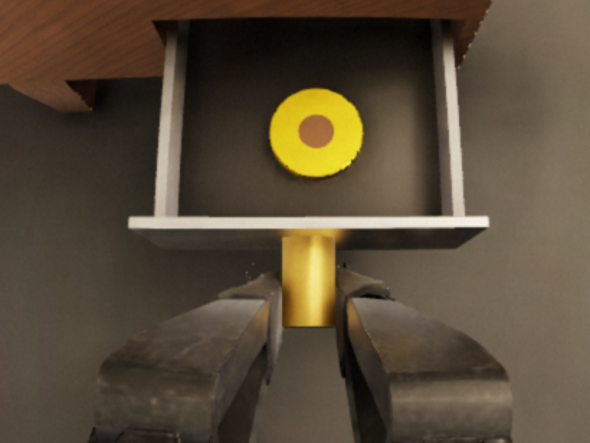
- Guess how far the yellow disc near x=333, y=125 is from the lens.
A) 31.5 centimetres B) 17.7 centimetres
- B
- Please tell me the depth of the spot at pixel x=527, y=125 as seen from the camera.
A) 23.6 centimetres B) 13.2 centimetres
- A
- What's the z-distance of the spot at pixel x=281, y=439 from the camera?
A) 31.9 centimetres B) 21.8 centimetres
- B
